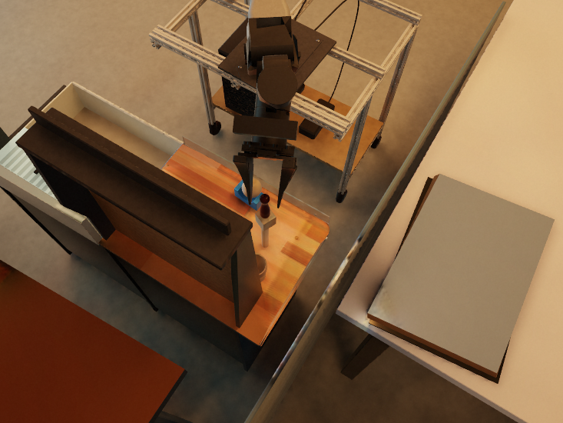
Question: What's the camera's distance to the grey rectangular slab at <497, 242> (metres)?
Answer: 0.83 m

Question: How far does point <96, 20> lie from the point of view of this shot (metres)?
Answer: 2.03 m

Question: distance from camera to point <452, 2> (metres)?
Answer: 2.11 m

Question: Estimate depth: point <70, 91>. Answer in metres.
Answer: 1.20 m

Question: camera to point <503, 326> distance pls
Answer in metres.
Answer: 0.77 m

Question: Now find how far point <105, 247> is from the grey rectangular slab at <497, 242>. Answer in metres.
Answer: 0.75 m

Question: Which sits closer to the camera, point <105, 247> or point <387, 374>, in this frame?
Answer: point <105, 247>

